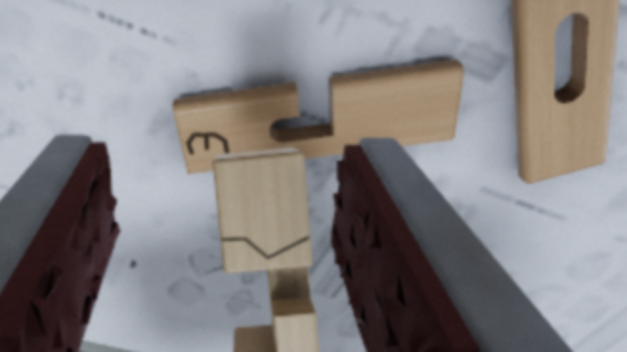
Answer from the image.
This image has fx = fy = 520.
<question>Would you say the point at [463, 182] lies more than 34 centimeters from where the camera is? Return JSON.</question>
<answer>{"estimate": false}</answer>
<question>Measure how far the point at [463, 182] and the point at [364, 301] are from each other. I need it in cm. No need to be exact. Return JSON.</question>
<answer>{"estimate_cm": 16}</answer>
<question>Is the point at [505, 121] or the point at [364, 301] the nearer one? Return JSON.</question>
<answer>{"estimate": "point at [364, 301]"}</answer>
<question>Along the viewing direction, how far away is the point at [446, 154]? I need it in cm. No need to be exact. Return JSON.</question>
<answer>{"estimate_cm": 20}</answer>
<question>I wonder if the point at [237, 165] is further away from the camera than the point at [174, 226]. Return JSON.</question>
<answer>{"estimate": false}</answer>
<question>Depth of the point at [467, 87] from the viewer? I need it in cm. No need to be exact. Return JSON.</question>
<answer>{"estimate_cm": 19}</answer>
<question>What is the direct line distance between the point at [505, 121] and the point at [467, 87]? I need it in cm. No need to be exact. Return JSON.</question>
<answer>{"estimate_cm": 2}</answer>
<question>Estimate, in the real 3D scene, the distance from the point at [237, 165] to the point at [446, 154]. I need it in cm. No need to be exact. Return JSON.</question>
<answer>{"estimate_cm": 11}</answer>
